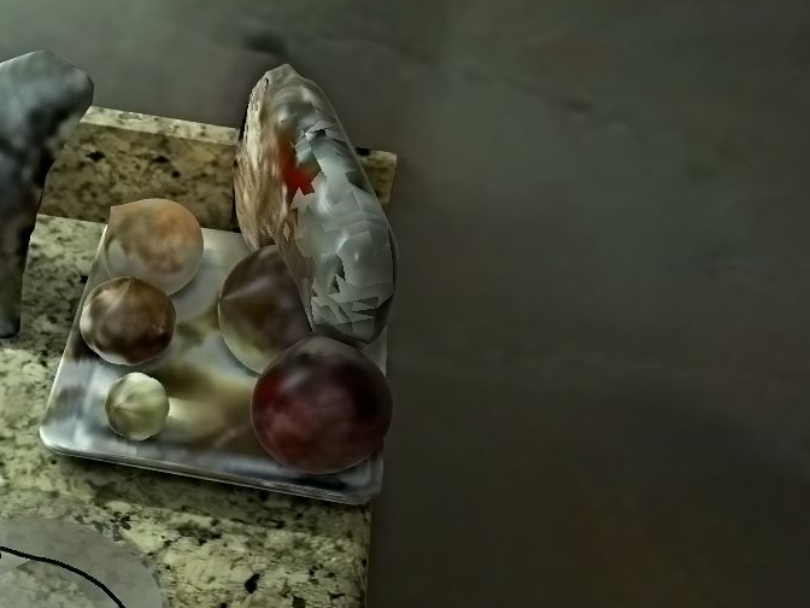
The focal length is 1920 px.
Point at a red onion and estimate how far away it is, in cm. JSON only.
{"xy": [326, 387], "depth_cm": 134.0}
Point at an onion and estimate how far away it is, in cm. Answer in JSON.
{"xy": [174, 232], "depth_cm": 145.8}
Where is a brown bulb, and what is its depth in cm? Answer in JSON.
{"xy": [127, 325], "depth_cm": 140.8}
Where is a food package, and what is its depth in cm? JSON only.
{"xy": [321, 176], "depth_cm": 135.7}
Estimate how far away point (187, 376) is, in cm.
145.5
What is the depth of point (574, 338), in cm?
167.0
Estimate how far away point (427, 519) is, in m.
1.849
